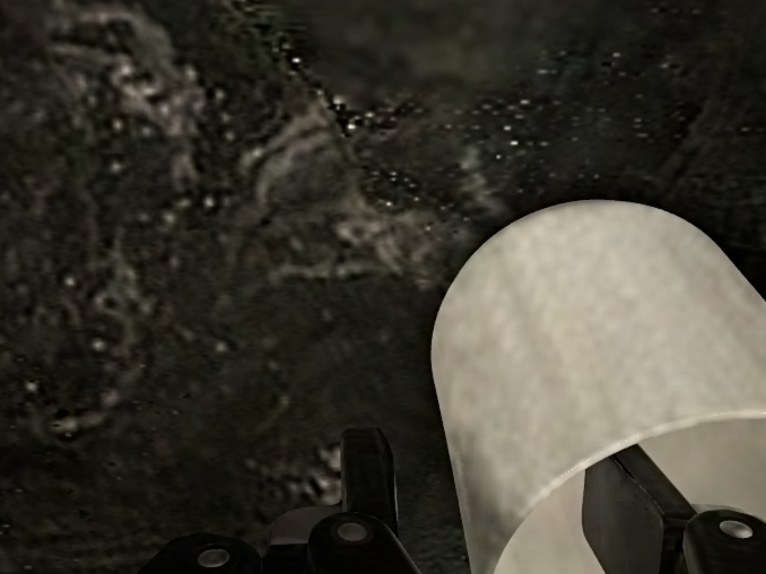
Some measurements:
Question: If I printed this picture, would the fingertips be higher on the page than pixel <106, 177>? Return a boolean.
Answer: False.

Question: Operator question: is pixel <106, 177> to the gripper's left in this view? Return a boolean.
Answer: True

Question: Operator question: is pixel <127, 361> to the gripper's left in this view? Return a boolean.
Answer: True

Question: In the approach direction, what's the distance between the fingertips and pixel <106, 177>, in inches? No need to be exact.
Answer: 2 in forward.

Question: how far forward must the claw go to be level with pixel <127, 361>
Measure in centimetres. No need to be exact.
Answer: Roughly 7 cm ahead of the tips.

